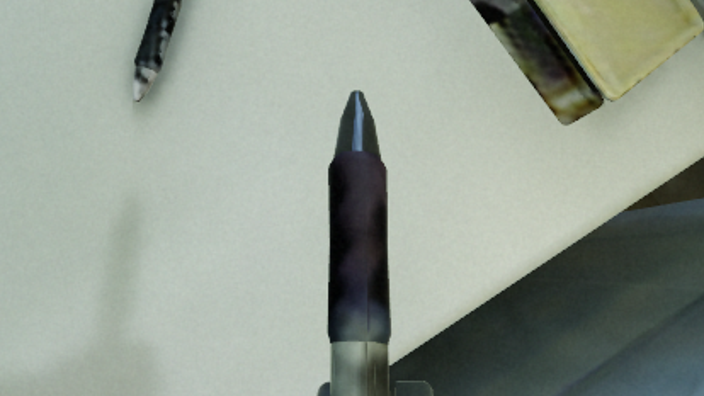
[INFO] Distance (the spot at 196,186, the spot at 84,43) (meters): 0.079
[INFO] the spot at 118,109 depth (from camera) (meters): 0.280
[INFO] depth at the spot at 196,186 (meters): 0.279
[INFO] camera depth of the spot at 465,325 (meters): 0.760
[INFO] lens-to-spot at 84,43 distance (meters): 0.282
